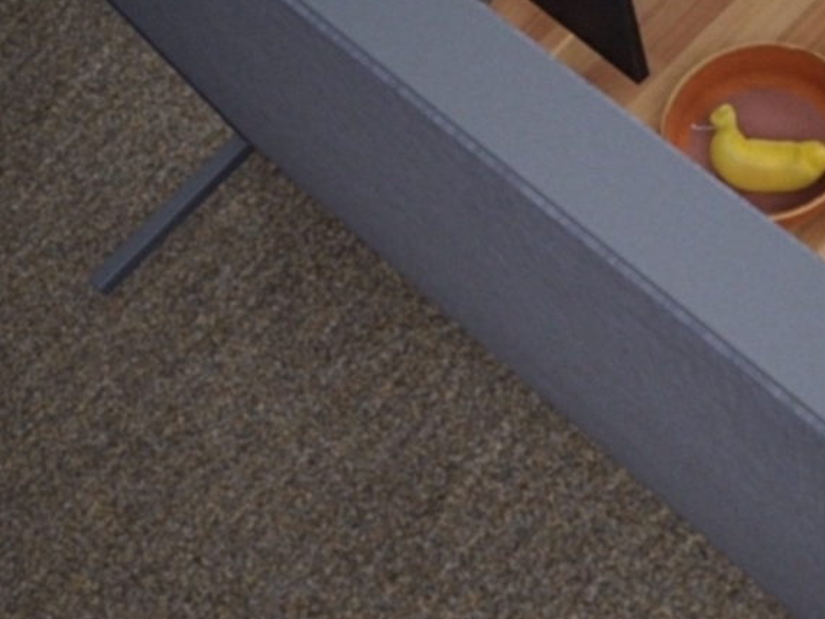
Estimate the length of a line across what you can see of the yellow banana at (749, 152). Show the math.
True size ~ 5.0 cm
Opposite edges: (713, 138), (816, 179)
Size in the image = sqrt((816 - 713)**2 + (179 - 138)**2) = 111 px
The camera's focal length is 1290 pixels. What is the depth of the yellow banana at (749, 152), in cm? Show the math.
Distance from the camera = focal length * true size / size in the image = 1290 * 5.0 / 111 = 58.1 cm
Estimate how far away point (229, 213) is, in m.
1.246
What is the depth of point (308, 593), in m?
1.118
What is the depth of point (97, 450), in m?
1.188
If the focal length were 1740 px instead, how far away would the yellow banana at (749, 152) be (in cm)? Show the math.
Distance from the camera = focal length * true size / size in the image = 1740 * 5.0 / 111 = 78.4 cm
